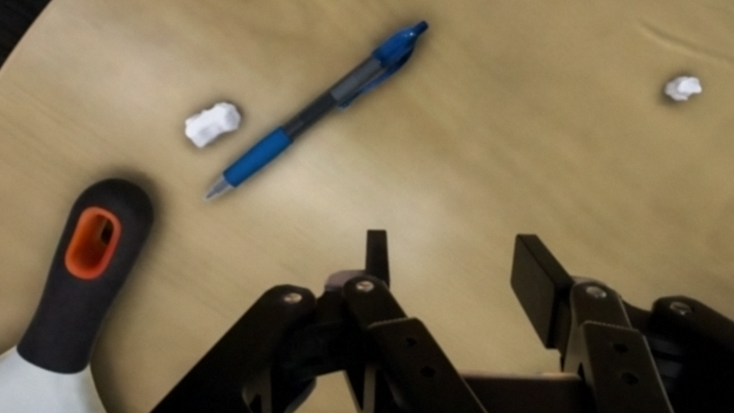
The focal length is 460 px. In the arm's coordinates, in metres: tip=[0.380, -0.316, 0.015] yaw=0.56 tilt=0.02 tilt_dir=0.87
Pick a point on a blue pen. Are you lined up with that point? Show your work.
Blue pen: pixel (360, 78)
Going straight down, the gripper lands at: (421, 186)
Offset right in the image ≈ -0.035 m
Offset up in the image ≈ 0.057 m
Image right, in the arm's axes = (cos(yaw), sin(yaw)) = (cos(0.56), sin(0.56)) = (0.847, 0.531)
Image up, in the arm's axes = (-sin(yaw), cos(yaw)) = (-0.531, 0.847)
Move = offset right × image right + offset up × image up = -0.035 × (0.847, 0.531) + 0.057 × (-0.531, 0.847) = (-0.060, 0.030) m
Goal = tip + move = (0.380, -0.316) + (-0.060, 0.030) = (0.320, -0.286) m
Length of the move = √((-0.060)² + 0.030²) = 0.067 m
Lined up (within 0.02 m)? 0.067 ≥ 0.02, so no
